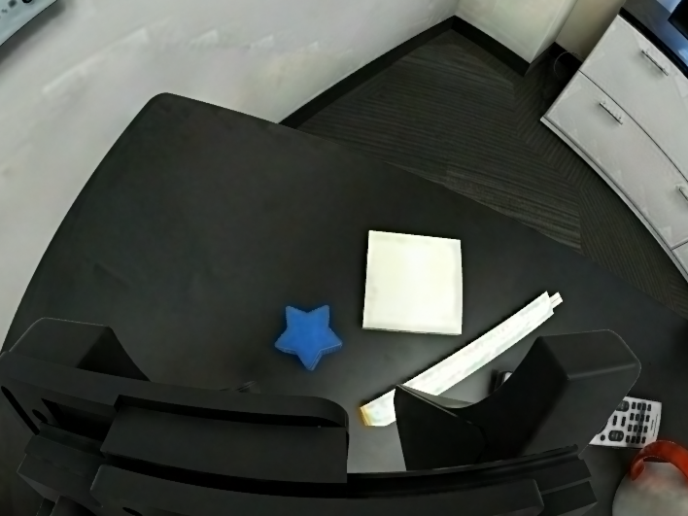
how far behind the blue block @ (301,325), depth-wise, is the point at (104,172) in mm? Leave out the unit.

78

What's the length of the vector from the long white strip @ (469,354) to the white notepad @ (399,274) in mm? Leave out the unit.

83

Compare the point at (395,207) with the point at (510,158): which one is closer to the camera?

point at (395,207)

